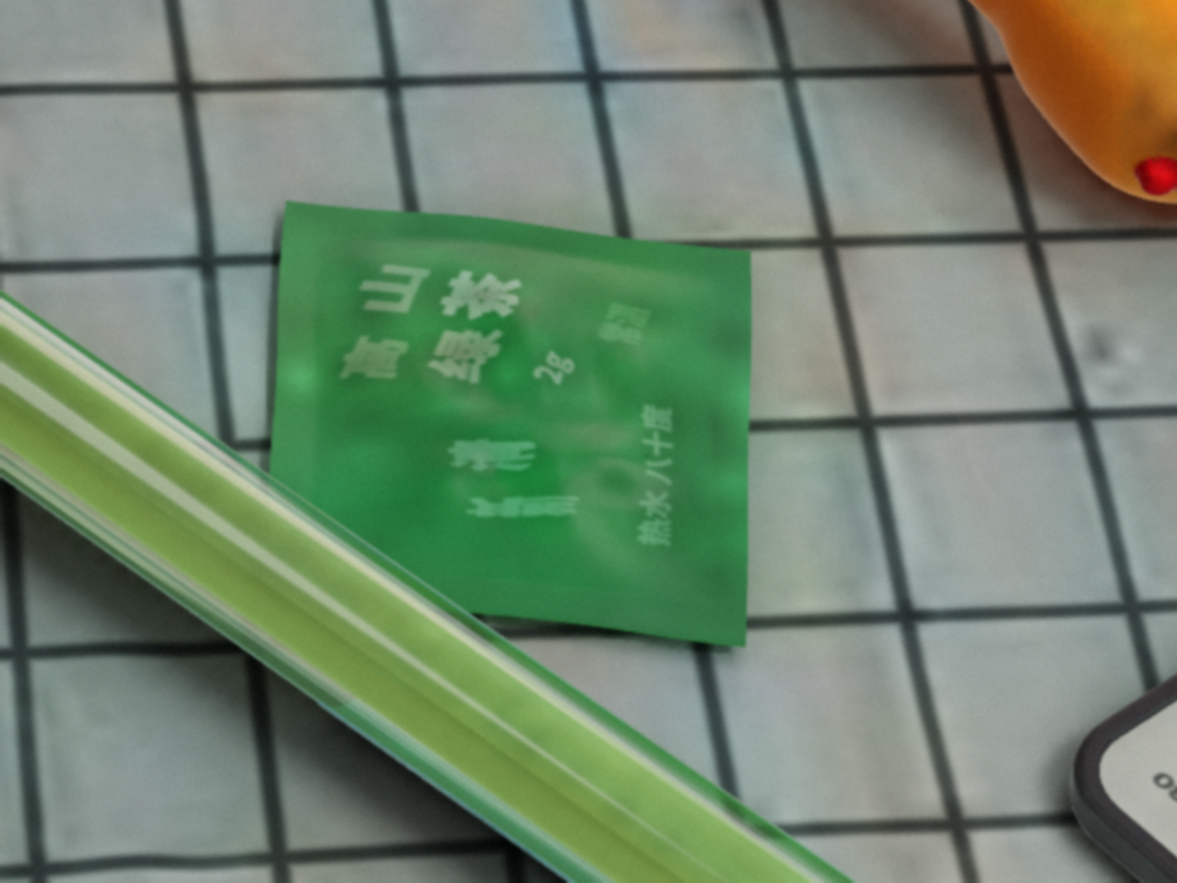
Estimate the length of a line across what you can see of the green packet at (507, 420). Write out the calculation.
True span ≈ 8.3 cm
Opposite edges: (276, 394), (747, 447)
Apparent span = sqrt((747 - 276)^2 + (447 - 394)^2) = 474 px
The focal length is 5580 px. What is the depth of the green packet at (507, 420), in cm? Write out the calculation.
Distance = focal length * true span / apparent span = 5580 * 8.3 / 474 = 97.7 cm
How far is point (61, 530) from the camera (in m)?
0.950
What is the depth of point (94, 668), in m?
0.928
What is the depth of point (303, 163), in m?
1.023
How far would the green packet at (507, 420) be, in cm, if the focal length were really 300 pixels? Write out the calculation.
Distance = focal length * true span / apparent span = 300 * 8.3 / 474 = 5.3 cm
